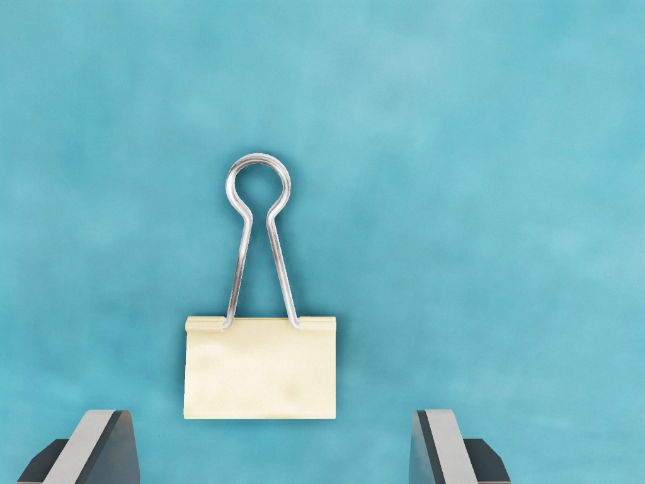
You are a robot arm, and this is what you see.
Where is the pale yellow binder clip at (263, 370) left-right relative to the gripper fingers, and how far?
3 mm left
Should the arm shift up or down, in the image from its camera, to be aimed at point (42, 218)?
up
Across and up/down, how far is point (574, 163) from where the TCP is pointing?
63 mm right / 50 mm up
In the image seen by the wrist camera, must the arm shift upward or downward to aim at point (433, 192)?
up
